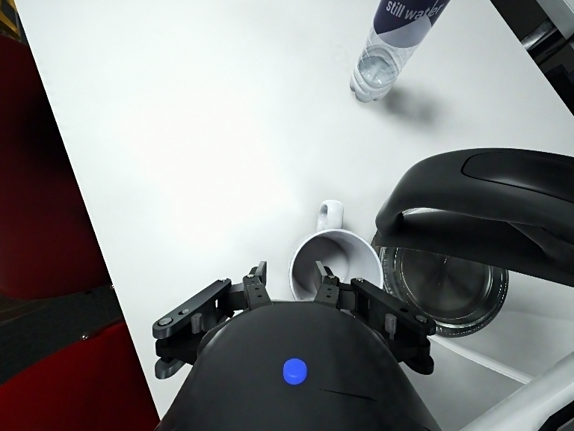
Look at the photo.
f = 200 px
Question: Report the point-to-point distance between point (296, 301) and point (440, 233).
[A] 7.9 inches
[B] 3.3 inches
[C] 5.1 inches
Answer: C

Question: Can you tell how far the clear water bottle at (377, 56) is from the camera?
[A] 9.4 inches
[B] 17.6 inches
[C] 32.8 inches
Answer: A

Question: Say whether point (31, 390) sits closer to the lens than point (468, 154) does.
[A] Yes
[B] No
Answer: B

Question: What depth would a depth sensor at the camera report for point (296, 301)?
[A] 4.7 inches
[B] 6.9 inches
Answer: A

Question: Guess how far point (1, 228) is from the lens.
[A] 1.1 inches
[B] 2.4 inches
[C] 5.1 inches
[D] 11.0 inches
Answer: D

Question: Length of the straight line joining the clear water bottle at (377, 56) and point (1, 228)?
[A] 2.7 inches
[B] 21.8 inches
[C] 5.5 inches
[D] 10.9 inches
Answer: B

